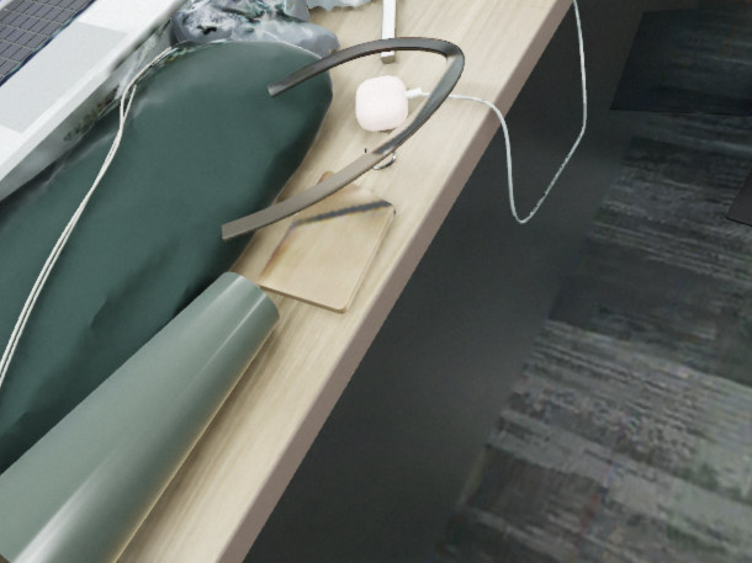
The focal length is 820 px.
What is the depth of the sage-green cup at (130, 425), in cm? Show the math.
Actual size ≈ 7.8 cm
Edges: (97, 388), (174, 473)
Apparent size = √((174 - 97)² + (473 - 388)²) = 115 px
Depth = focal length · actual size / apparent size = 820 · 7.8 / 115 = 55.6 cm
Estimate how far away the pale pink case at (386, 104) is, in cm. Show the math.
Actual size ≈ 4.7 cm
Edges: (356, 104), (407, 104)
Apparent size = 407 - 356 = 51 px
Depth = focal length · actual size / apparent size = 820 · 4.7 / 51 = 75.6 cm
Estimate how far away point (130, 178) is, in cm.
68.2
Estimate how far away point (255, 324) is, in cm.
59.8
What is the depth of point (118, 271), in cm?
62.6
